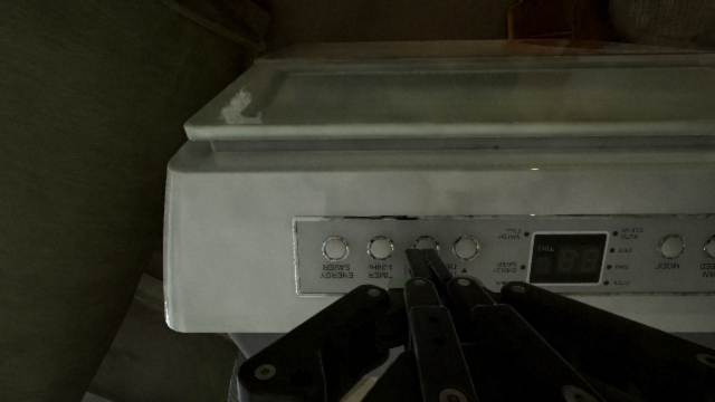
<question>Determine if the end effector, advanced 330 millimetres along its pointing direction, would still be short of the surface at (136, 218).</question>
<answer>No</answer>
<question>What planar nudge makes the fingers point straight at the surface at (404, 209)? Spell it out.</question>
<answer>Left: seven millimetres, then up: twenty-eight millimetres</answer>
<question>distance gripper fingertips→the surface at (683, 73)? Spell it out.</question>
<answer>Two hundred eighty-five millimetres</answer>
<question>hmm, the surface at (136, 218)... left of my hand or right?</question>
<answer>Left</answer>
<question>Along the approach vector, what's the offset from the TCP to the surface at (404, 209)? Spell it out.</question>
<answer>Thirteen millimetres</answer>
